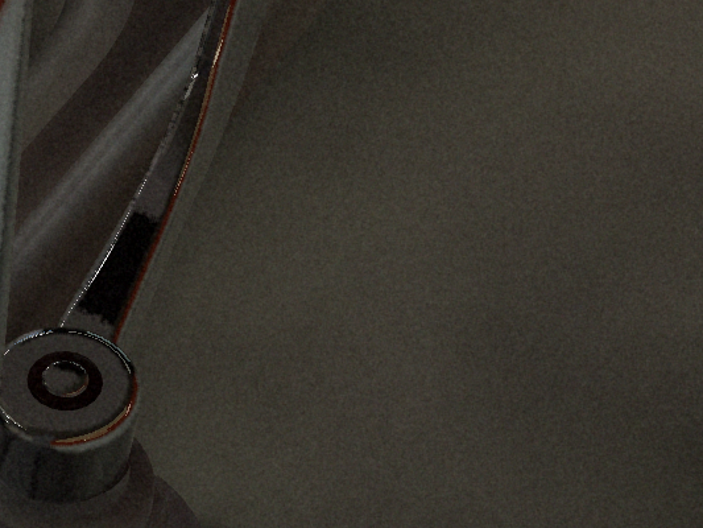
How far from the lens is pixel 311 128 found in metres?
0.64

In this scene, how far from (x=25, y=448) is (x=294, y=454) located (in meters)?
0.09

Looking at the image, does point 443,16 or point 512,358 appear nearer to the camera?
point 512,358

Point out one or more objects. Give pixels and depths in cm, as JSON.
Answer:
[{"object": "faucet handle", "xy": [85, 430], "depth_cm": 50.8}]

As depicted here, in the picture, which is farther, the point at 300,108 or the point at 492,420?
the point at 300,108

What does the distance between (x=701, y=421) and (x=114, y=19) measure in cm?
12.4

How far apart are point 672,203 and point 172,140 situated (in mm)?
124

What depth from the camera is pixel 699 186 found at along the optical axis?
2.102ft

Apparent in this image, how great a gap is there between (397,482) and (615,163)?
8.2cm

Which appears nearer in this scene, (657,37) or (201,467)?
(201,467)

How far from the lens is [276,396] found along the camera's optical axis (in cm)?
59.9

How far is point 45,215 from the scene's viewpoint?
0.61m

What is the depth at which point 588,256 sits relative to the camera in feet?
2.06

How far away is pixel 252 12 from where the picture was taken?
557mm

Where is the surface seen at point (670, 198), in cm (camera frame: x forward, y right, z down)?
(63.8, 5.4, -1.1)

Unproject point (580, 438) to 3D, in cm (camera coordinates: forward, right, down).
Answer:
(60.2, 3.7, 2.8)

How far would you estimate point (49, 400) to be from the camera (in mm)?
509

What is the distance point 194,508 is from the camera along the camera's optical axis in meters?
0.58
